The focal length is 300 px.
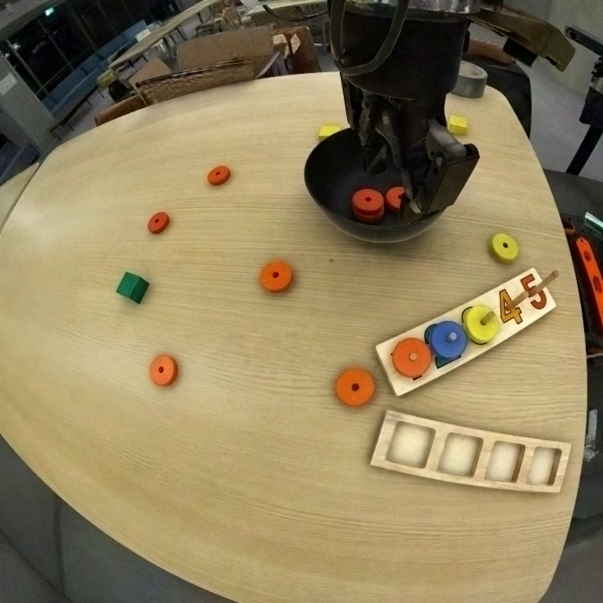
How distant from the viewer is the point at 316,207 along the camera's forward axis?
1.203 ft

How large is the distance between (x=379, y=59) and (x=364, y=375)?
0.812 ft

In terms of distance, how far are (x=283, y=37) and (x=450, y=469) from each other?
47.57 inches

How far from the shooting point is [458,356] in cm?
25.4

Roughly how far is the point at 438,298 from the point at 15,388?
726mm

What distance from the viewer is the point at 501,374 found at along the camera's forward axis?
248mm

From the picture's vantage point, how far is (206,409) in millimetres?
293

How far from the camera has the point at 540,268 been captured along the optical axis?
278mm

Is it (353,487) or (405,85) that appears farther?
(353,487)

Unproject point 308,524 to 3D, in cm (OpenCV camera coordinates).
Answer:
(0.6, 21.6, 23.0)

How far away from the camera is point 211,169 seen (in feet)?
1.447

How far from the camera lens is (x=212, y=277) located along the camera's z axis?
13.99 inches

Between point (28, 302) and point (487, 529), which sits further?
point (28, 302)

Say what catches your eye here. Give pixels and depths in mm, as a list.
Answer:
- orange disc (414,370): 249 mm
- cardboard box (154,90): 580 mm
- yellow disc (482,336): 246 mm
- slotted wooden tray (528,465): 195 mm

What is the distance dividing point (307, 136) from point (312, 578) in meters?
0.590

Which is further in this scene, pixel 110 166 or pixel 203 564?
pixel 110 166

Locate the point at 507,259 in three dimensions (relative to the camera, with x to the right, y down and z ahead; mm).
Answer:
(238, -49, 282)

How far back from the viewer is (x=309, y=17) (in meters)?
0.175
